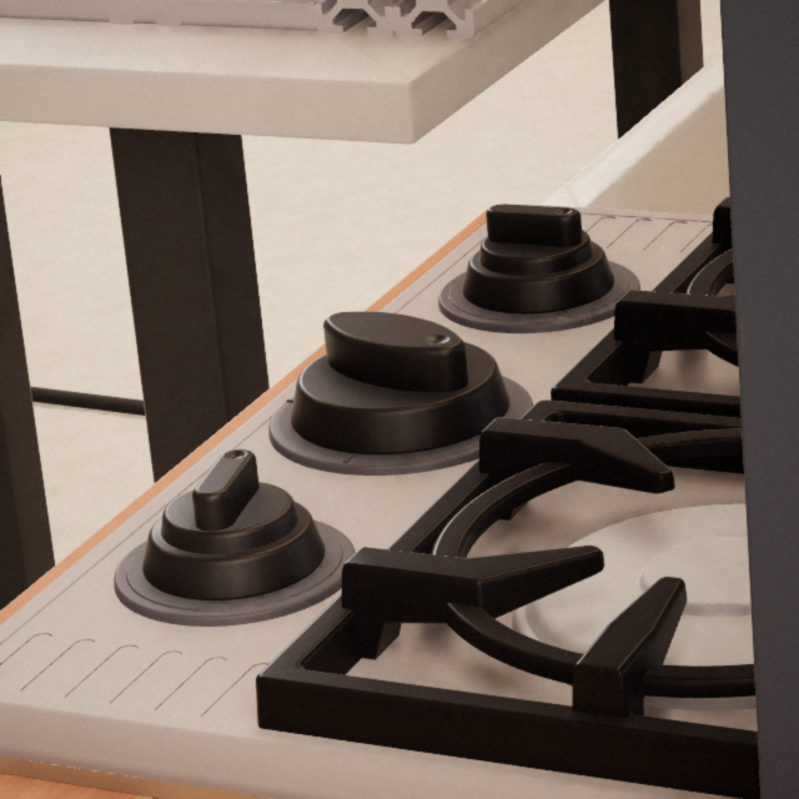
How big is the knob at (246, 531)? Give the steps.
True size ≈ 3.1 cm
Edge pixels: (179, 596), (288, 492)
Size in the image = √((288 - 179)² + (596 - 492)²) = 151 px
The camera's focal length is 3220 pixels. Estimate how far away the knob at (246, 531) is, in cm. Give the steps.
Distance = focal length × true size / size in the image = 3220 × 3.1 / 151 = 66.1 cm
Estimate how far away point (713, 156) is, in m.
1.004
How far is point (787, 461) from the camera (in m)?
0.483
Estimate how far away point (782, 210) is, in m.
0.467
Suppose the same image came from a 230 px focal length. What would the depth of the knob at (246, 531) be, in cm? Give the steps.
Distance = focal length × true size / size in the image = 230 × 3.1 / 151 = 4.7 cm
